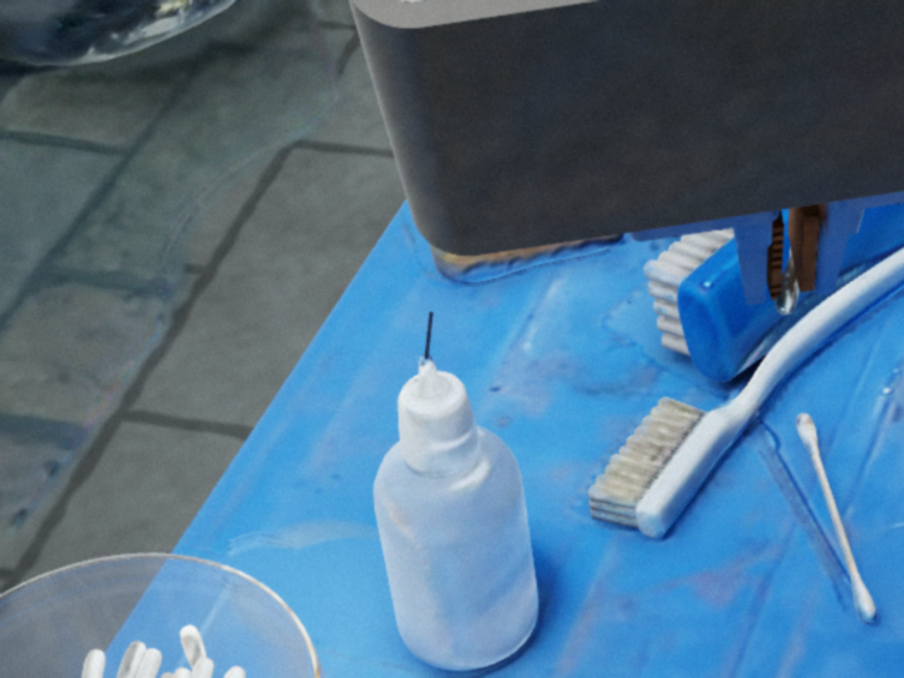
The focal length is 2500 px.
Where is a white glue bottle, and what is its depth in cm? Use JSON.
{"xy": [434, 531], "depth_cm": 55.6}
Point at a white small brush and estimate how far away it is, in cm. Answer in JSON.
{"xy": [644, 493], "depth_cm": 61.3}
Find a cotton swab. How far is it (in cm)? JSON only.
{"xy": [860, 591], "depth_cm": 58.8}
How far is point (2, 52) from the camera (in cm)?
163.0
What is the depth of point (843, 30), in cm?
37.0
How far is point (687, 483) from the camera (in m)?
0.616
